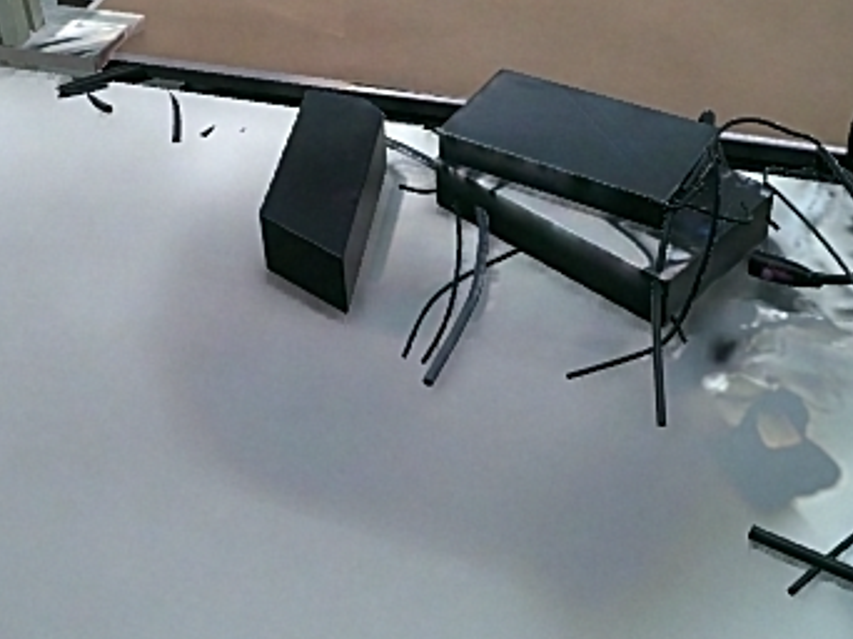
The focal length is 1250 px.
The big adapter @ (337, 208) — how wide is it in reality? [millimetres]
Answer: I'd say 72 mm.
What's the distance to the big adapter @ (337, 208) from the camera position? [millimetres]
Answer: 752 mm.
